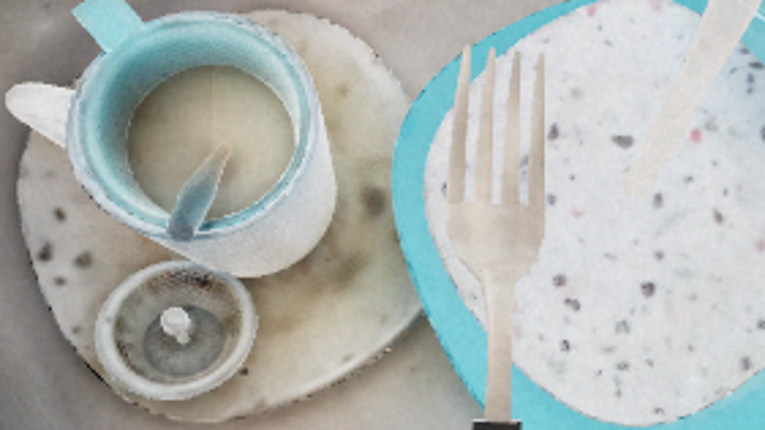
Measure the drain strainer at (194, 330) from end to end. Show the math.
True size ≈ 6.4 cm
Opposite edges: (95, 330), (255, 330)
Apparent size = 255 - 95 = 160 px
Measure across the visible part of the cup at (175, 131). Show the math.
True size ≈ 7.5 cm
Opposite edges: (151, 223), (207, 16)
Apparent size = √((207 - 151)² + (223 - 16)²) = 214 px
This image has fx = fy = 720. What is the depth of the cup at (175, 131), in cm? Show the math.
Depth = focal length × true size / apparent size = 720 × 7.5 / 214 = 25.2 cm
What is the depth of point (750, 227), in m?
0.344
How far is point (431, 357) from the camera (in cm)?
34.2
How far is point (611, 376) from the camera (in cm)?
32.1
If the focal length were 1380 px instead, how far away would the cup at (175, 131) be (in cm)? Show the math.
Depth = focal length × true size / apparent size = 1380 × 7.5 / 214 = 48.4 cm
